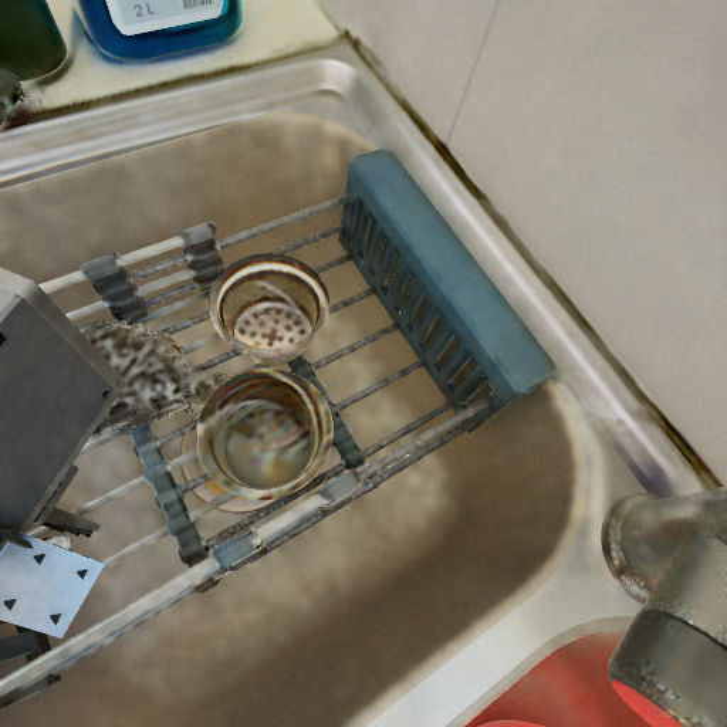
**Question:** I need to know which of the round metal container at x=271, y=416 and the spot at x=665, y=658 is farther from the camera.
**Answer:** The round metal container at x=271, y=416.

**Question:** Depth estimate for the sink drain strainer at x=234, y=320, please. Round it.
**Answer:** 34 centimetres.

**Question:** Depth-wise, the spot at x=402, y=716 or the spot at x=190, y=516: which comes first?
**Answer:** The spot at x=402, y=716.

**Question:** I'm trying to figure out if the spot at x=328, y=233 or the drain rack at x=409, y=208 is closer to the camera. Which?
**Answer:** The drain rack at x=409, y=208.

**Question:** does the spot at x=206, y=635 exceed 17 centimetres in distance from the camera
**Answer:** Yes.

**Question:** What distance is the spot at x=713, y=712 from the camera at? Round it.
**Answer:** 15 centimetres.

